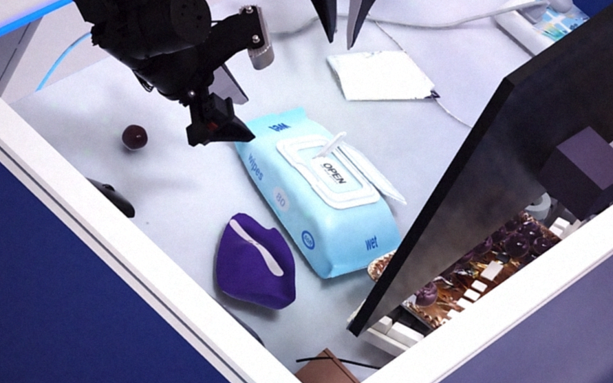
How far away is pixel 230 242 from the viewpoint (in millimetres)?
2458

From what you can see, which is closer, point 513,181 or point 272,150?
point 513,181

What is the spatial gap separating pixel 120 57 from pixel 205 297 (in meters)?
0.592

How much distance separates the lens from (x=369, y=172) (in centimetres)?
257.6

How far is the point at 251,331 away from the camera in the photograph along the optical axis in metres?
2.261

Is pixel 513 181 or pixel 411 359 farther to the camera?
pixel 513 181

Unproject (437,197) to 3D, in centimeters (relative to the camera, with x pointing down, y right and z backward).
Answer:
(0.6, 11.8, -208.4)

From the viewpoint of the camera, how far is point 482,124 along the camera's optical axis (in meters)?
2.016

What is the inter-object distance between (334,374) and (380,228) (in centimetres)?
21.4

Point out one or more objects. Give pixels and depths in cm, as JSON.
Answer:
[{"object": "white rectangular slab", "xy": [394, 80], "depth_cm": 274.3}, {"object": "grey cable", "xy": [464, 20], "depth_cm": 285.2}, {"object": "dark red round fruit", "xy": [135, 141], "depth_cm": 250.5}, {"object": "sky blue wet wipes packet", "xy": [327, 215], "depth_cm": 247.4}]

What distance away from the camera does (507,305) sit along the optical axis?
1.896 meters

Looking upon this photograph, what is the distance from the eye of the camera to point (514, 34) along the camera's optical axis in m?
2.884

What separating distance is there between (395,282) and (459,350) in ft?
1.110

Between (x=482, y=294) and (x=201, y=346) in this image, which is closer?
(x=201, y=346)

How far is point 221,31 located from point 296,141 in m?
0.224

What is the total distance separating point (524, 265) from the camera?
253.5 centimetres

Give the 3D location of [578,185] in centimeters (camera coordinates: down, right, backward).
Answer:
(-0.6, 27.2, -230.8)

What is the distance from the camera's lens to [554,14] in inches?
114.16
